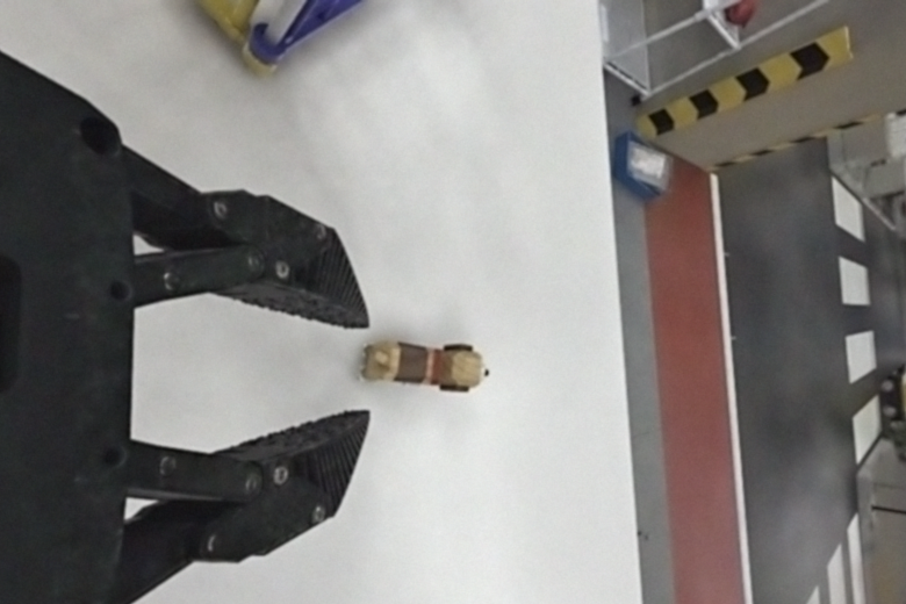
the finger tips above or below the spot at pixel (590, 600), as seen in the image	Above.
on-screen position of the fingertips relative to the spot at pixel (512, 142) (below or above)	Below.
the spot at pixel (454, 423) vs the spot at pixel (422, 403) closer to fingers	The spot at pixel (422, 403).
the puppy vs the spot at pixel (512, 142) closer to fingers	The puppy.
